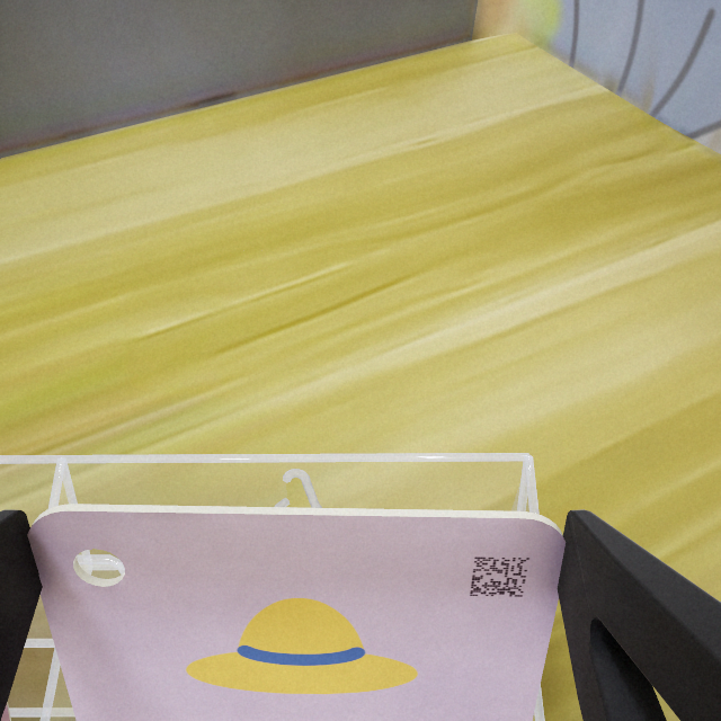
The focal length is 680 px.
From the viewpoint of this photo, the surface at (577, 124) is 0.41 m away.
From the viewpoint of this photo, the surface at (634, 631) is 0.08 m away.
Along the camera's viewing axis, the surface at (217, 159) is 0.38 m out.
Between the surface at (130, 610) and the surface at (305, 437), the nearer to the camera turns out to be the surface at (130, 610).
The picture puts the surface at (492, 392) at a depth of 0.27 m.
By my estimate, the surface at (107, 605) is 0.11 m from the camera.
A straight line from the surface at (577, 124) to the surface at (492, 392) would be 0.22 m long.
